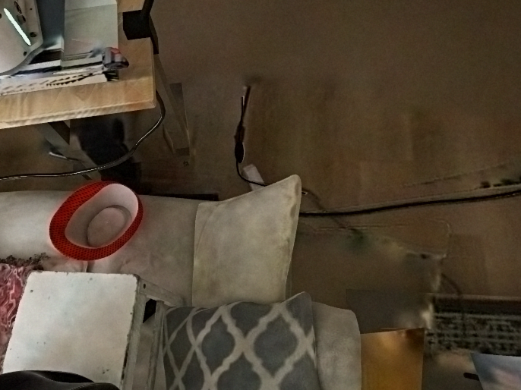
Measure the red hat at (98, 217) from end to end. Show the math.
Actual span ≈ 25.5 cm
Edges: (63, 254), (129, 187)
Span in pixels = √((129 - 63)² + (254 - 187)²) = 94 px
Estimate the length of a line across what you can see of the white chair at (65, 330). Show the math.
Actual span ≈ 31.1 cm
Edges: (15, 317), (157, 356)
Span in pixels = √((157 - 15)² + (356 - 317)²) = 147 px
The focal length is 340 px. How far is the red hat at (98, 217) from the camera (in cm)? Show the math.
Depth = focal length × actual span / span in pixels = 340 × 25.5 / 94 = 92.2 cm
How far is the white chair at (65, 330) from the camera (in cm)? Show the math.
Depth = focal length × actual span / span in pixels = 340 × 31.1 / 147 = 71.9 cm
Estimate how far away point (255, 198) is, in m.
0.797
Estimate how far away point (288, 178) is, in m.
0.760
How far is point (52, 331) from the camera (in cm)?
69.0
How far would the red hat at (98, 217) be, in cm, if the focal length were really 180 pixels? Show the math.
Depth = focal length × actual span / span in pixels = 180 × 25.5 / 94 = 48.8 cm
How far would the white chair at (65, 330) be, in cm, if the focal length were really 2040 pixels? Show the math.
Depth = focal length × actual span / span in pixels = 2040 × 31.1 / 147 = 431.6 cm
